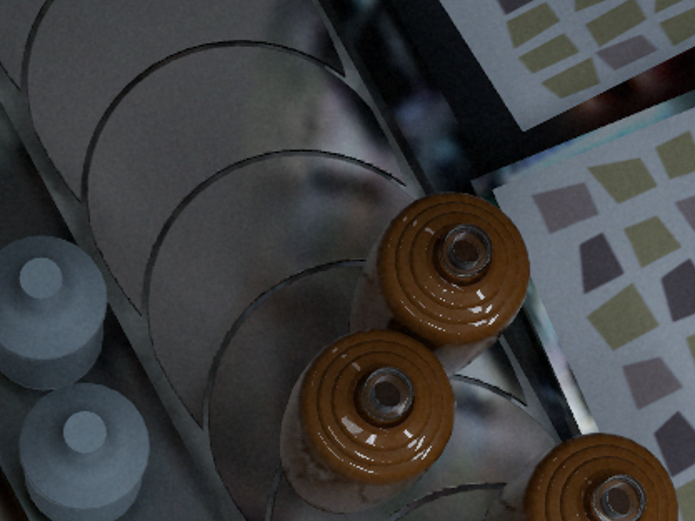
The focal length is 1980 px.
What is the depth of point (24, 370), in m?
1.140
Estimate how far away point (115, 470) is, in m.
1.058
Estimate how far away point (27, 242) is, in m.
1.079
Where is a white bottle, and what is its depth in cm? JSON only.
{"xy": [80, 480], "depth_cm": 105.2}
